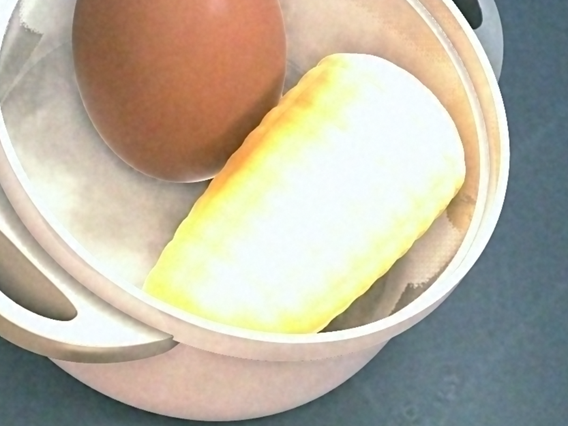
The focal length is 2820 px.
closest between pixel (565,111) and the toy corn cob at (339,219): the toy corn cob at (339,219)
true distance pixel (565,111) to the toy corn cob at (339,219): 12.3 cm
excess range of pixel (554,131) relative to pixel (247,243): 10.3 cm
pixel (65,371) distance from lens: 61.4 cm
camera-to-pixel (155,208) distance: 64.6 cm
lens-to-pixel (399,412) distance: 64.4 cm
